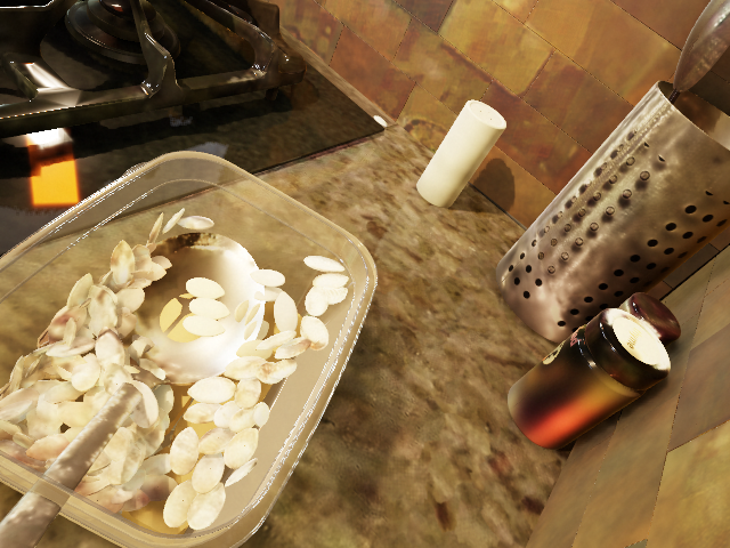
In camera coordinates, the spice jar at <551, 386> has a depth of 30.8 centimeters.
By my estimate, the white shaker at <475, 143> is 42.1 centimeters from the camera.
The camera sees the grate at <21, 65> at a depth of 31.6 centimeters.
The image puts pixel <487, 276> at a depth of 43.0 centimeters.
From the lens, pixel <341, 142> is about 46.4 centimeters away.
